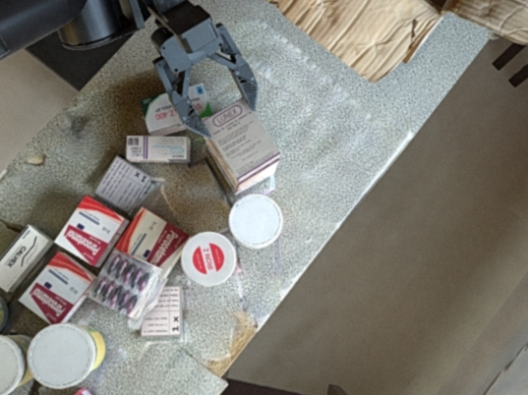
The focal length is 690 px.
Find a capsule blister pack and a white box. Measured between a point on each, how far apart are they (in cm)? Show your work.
Capsule blister pack: at (133, 280), depth: about 106.1 cm
White box: at (140, 151), depth: about 109.8 cm
Difference across the image: about 20.0 cm
Depth difference = 109.8 - 106.1 = 3.7 cm
Straight-line distance = sqrt(difference across the image^2 + depth difference^2) = sqrt(20.0^2 + 3.7^2) = 20.3 cm
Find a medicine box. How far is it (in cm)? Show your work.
Pixel: (245, 143)
Opposite edges: (222, 109), (260, 168)
Apparent size = sqrt((260 - 222)^2 + (168 - 109)^2) = 70 px
True size: about 10.2 cm
Depth = focal length * true size / apparent size = 690 * 10.2 / 70 = 100.5 cm
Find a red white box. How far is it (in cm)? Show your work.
Pixel: (150, 234)
Opposite edges: (127, 227), (177, 259)
Apparent size = sqrt((177 - 127)^2 + (259 - 227)^2) = 59 px
True size: about 9.2 cm
Depth = focal length * true size / apparent size = 690 * 9.2 / 59 = 107.6 cm
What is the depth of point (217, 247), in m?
1.037
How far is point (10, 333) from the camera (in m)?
1.085
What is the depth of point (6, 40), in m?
0.725
